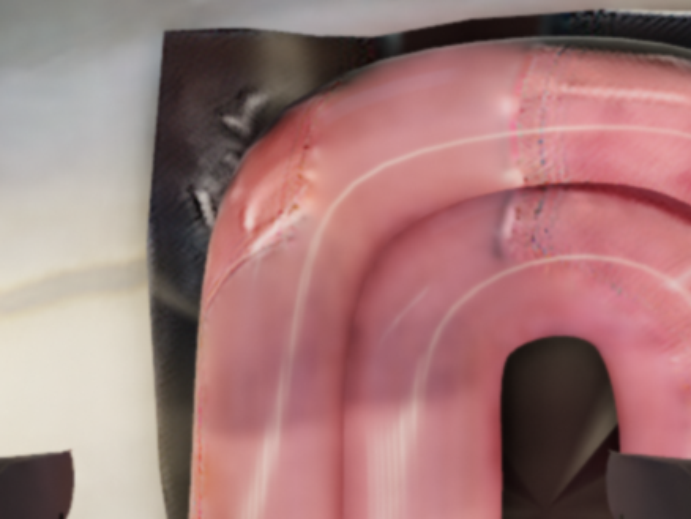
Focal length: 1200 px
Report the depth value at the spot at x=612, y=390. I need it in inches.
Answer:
8 in
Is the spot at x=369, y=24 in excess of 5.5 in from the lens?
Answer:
Yes
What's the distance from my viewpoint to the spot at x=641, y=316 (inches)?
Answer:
7 in
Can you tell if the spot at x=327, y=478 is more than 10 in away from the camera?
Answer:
No
